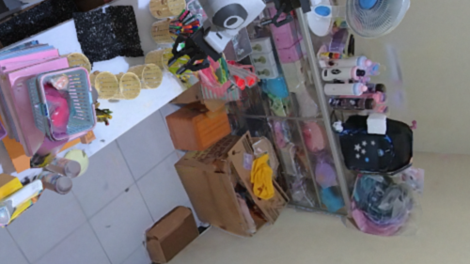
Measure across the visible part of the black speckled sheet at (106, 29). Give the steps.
Physical size ≈ 16.3 cm
Edge pixels: (101, 7), (113, 58)
Size in the image = sqrt((113 - 101)^2 + (58 - 7)^2) = 52 px
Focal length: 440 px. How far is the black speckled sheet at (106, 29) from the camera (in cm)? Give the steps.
Distance = focal length * physical size / size in the image = 440 * 16.3 / 52 = 137.9 cm
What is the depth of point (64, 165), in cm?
120.4
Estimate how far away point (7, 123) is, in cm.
111.8
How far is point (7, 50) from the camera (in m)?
1.16
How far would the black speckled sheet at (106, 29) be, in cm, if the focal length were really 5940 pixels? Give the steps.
Distance = focal length * physical size / size in the image = 5940 * 16.3 / 52 = 1862.0 cm
